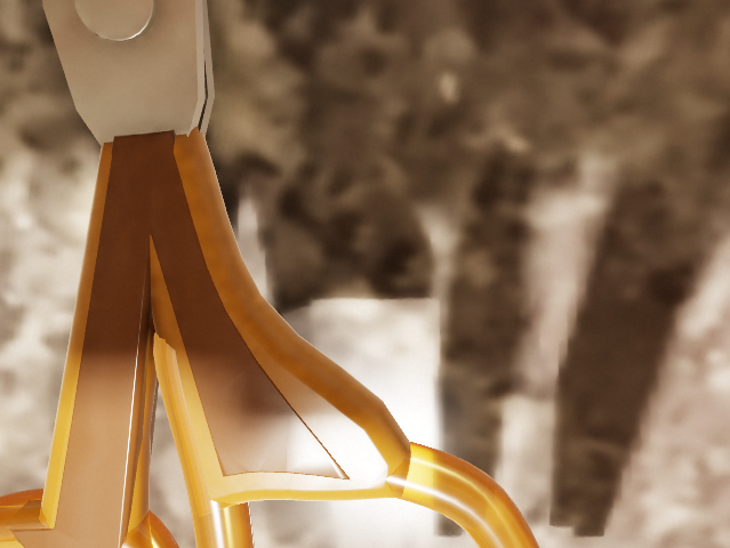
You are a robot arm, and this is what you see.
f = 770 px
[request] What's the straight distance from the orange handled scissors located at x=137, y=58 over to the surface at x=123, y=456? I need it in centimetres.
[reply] About 3.1 cm
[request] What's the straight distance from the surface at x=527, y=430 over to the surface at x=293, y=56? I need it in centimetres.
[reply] About 4.8 cm
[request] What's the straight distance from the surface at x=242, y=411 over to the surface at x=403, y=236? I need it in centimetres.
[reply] About 3.0 cm
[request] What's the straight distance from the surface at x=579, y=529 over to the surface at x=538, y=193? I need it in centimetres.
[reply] About 4.1 cm
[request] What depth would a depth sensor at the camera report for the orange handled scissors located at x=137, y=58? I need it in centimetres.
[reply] About 5.7 cm
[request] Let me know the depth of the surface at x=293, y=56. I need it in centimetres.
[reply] About 8.1 cm
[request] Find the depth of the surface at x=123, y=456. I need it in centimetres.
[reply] About 6.3 cm
